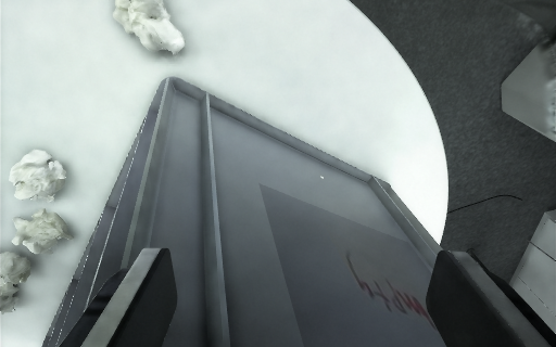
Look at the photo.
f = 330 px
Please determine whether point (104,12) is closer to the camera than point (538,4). yes
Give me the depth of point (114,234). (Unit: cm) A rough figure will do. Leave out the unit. 22
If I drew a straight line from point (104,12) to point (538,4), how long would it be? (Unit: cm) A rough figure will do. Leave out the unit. 145
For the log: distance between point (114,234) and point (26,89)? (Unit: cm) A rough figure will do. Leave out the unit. 26
